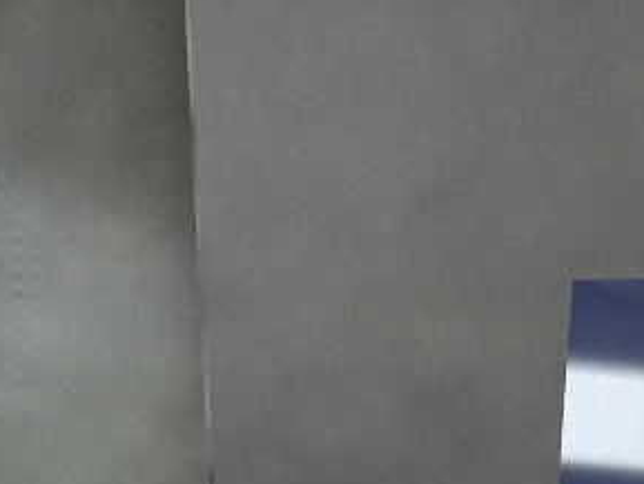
Checking the spot at <192, 302> against the spot at <404, 393>, the farther from the camera turns out to be the spot at <192, 302>.
Out of the spot at <110, 456> and the spot at <395, 320>, closest to the camera is the spot at <395, 320>.
The spot at <41, 27> is more remote from the camera than the spot at <261, 161> by 3.0 cm.
